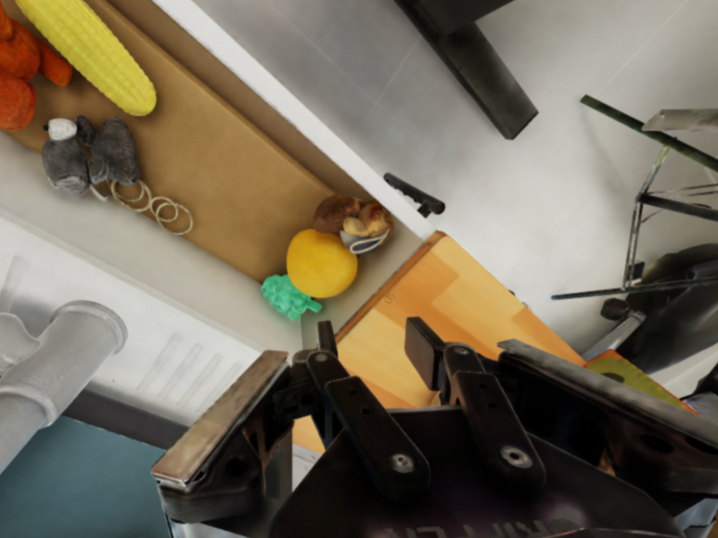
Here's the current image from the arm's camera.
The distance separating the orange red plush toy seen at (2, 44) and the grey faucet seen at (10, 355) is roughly 7.5 in.
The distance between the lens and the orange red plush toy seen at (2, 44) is 6.9 in.
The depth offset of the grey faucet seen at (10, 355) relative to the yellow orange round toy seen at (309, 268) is -4.8 in.
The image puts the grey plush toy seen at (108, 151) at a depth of 8.8 in.
